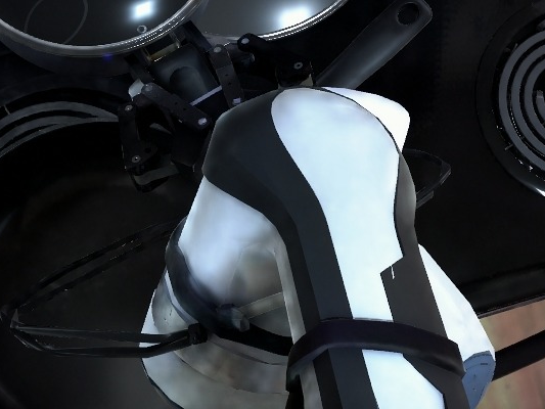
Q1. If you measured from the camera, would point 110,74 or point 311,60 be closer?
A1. Point 110,74.

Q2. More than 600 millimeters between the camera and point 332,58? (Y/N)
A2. Y.

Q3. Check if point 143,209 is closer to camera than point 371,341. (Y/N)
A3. N.

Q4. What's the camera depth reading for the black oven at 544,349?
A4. 1135 millimeters.

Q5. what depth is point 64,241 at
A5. 1026 millimeters.

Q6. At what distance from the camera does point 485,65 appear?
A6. 1093 millimeters.

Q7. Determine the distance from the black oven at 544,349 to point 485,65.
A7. 258 millimeters.

